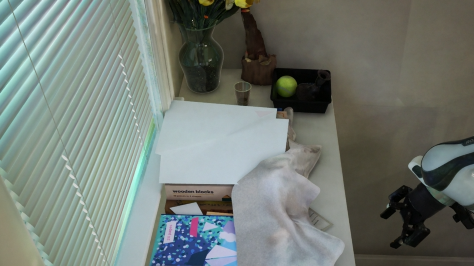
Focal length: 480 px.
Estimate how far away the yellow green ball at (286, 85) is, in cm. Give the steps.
True size ≈ 6.4 cm
Edges: (283, 96), (289, 76)
Apparent size = √((289 - 283)² + (96 - 76)²) = 21 px
Distance = focal length × true size / apparent size = 480 × 6.4 / 21 = 146.3 cm
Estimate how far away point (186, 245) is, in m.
0.968
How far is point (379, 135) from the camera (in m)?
1.731
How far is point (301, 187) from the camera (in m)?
1.045
